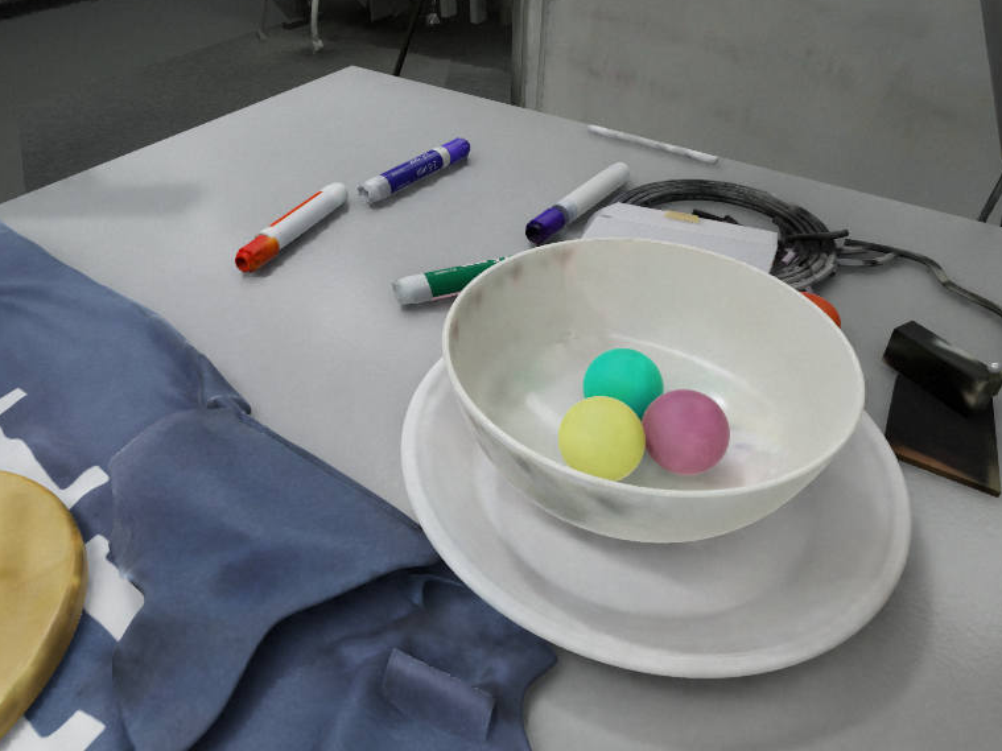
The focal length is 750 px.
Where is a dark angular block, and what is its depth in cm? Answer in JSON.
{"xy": [943, 391], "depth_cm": 40.1}
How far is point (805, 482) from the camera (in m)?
0.280
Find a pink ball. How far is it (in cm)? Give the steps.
Location: (679, 421)
Edge pixels: (685, 389), (685, 475)
Size in the image = 475 - 389 = 86 px
Physical size ≈ 3.8 cm
Depth = focal length × physical size / size in the image = 750 × 3.8 / 86 = 33.1 cm
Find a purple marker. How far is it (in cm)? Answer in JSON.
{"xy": [368, 189], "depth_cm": 59.2}
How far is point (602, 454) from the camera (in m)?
0.328
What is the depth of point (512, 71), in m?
1.375
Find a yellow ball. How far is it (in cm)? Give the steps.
Location: (607, 437)
Edge pixels: (561, 423), (644, 450)
Size in the image = √((644 - 561)² + (450 - 423)²) = 87 px
Physical size ≈ 3.8 cm
Depth = focal length × physical size / size in the image = 750 × 3.8 / 87 = 32.8 cm
